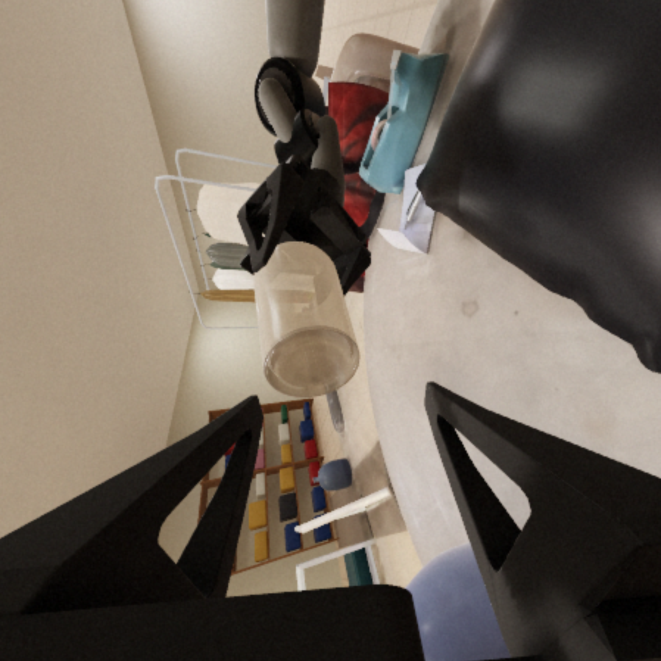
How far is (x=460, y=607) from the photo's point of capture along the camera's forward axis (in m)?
0.17

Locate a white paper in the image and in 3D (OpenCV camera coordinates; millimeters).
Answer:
[404,240], at (114, -128, 346)

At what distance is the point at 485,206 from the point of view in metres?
0.20

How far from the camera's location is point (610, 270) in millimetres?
121

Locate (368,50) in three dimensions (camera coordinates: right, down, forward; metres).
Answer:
(0.091, -0.577, 0.518)

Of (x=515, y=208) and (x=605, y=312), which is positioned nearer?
(x=605, y=312)

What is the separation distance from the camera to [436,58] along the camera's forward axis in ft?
0.98

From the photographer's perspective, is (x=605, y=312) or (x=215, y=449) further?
(x=605, y=312)

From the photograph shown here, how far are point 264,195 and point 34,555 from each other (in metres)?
0.22

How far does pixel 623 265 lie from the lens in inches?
4.51

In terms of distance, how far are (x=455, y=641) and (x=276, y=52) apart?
1.744 feet

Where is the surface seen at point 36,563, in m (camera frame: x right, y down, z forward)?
(-0.044, 0.036, 0.039)

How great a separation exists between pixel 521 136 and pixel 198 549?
0.898ft

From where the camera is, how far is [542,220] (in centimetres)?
15.1

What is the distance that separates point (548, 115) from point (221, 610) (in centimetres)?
24.4

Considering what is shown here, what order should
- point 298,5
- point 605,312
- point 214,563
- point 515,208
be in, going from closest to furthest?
point 214,563, point 605,312, point 515,208, point 298,5

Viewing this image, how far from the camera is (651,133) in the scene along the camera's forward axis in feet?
0.33

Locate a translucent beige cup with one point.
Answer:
[309,299]

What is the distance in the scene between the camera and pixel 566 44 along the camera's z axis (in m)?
0.13

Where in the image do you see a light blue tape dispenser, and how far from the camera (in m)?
(412, 81), 0.312 m
